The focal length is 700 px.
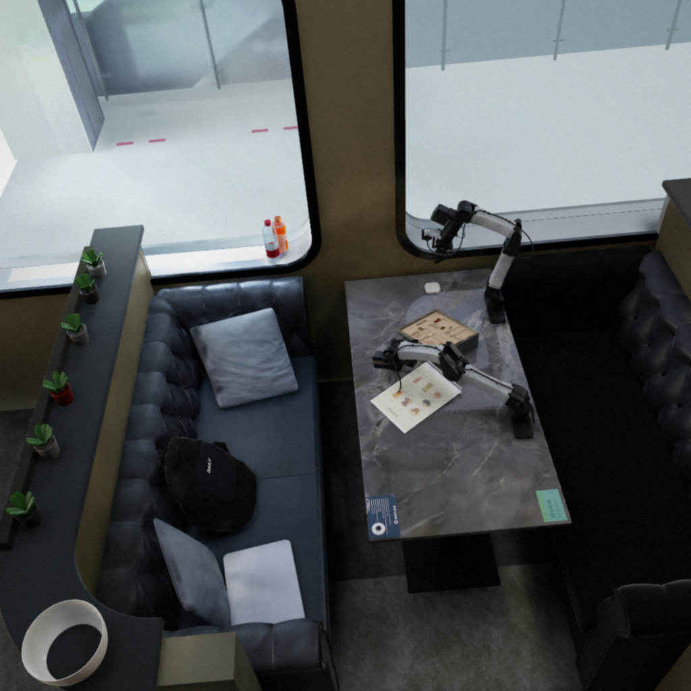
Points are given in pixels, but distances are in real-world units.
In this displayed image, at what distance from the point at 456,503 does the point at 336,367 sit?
144.2 centimetres

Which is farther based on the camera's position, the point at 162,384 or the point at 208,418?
the point at 208,418

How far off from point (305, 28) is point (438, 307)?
1.307m

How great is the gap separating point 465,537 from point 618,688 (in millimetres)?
837

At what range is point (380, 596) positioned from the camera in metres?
3.028

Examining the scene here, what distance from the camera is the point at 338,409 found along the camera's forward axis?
374.2cm

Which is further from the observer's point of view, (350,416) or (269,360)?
(350,416)

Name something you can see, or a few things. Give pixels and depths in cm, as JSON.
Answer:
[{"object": "black backpack", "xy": [198, 475], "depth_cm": 269.4}, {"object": "clear water bottle", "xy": [269, 241], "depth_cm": 317.7}, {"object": "grey cushion", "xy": [232, 363], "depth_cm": 320.2}, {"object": "green card", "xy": [551, 511], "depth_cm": 245.9}, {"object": "blue card", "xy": [381, 513], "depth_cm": 249.5}]

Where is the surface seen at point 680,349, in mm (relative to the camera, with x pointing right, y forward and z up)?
(1370, 2881, -18)

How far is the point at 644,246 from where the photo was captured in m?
3.278

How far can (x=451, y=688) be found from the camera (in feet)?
9.047

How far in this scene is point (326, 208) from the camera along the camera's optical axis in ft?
10.013

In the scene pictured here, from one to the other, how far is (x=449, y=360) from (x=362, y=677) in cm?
132.3

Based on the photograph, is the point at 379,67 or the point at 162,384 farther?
the point at 162,384

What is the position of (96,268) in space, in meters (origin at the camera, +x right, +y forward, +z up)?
(-0.995, 2.813, 0.308)

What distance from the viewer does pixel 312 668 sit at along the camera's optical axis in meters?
2.128

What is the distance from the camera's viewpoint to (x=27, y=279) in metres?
3.325

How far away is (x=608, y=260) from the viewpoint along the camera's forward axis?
3231mm
